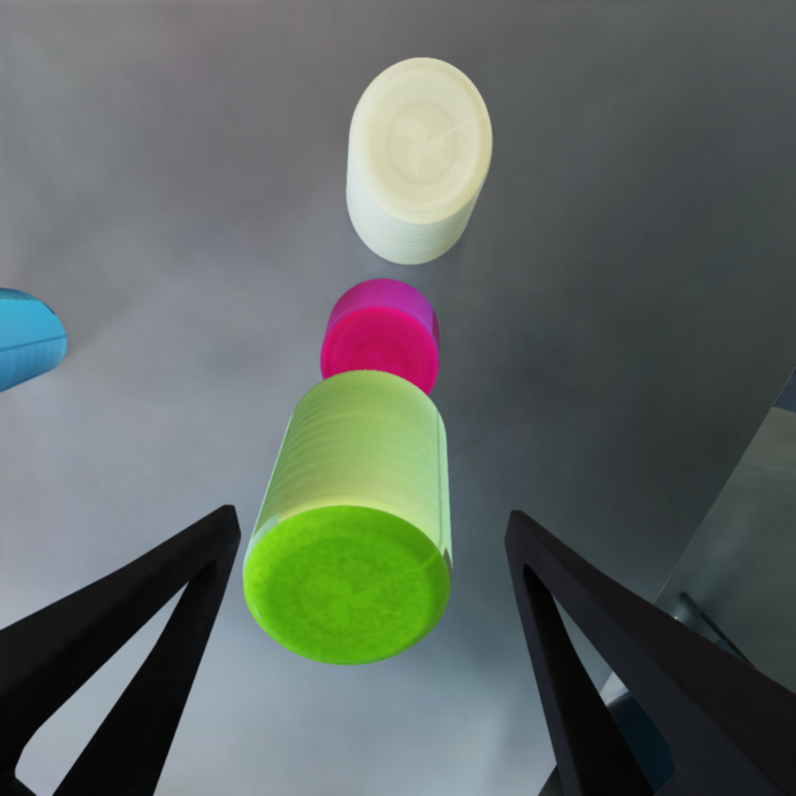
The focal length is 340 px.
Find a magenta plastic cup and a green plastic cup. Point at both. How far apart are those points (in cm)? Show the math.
Magenta plastic cup: at (372, 310), depth ≈ 14.4 cm
Green plastic cup: at (343, 463), depth ≈ 9.1 cm
Difference in the image plane ≈ 5.4 cm
Depth difference = 14.4 - 9.1 = 5.3 cm
Total distance = sqrt(difference in the image plane^2 + depth difference^2) = sqrt(5.4^2 + 5.3^2) = 7.6 cm
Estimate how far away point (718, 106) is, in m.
0.192
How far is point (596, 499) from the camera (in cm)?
27.5
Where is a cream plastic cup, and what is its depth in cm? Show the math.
Location: (425, 155)
Opposite edges: (348, 156), (489, 165)
Span in pixels = sqrt((489 - 348)^2 + (165 - 156)^2) = 141 px
Actual span ≈ 5.3 cm
Depth = focal length * actual span / span in pixels = 340 * 5.3 / 141 = 12.8 cm
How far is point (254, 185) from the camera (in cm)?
20.0
